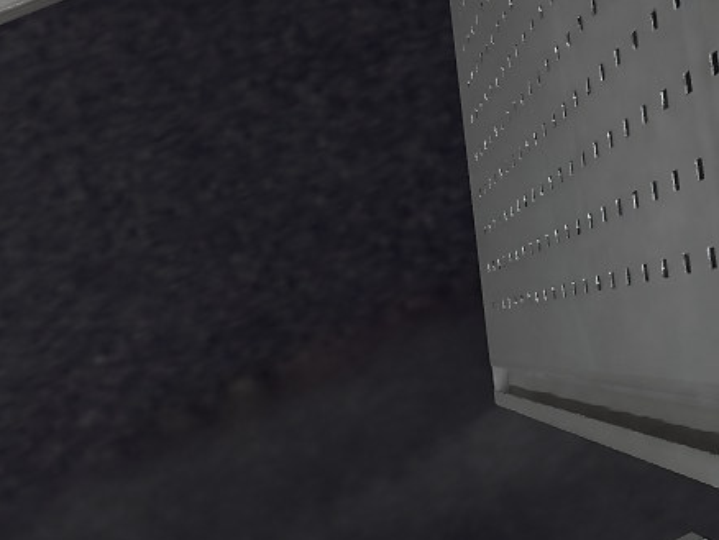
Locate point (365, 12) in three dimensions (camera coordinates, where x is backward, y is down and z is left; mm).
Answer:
(-1387, -293, -7)

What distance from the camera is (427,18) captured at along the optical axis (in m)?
1.39

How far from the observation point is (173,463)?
1355 millimetres

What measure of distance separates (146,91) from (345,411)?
415 mm

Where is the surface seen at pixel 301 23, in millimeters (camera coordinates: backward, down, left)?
(-1385, -279, 66)

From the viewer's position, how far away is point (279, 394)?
136.1cm

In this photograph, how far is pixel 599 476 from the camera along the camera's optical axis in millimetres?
1364

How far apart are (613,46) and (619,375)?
0.636 feet

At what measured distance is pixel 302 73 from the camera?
1382mm

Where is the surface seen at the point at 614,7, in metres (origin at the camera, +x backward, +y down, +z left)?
(-0.636, -0.138, -0.134)

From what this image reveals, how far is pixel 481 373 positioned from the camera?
1.37 m

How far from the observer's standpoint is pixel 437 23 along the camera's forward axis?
1388 millimetres

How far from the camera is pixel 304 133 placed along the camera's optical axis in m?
1.38

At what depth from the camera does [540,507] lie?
1.36 meters
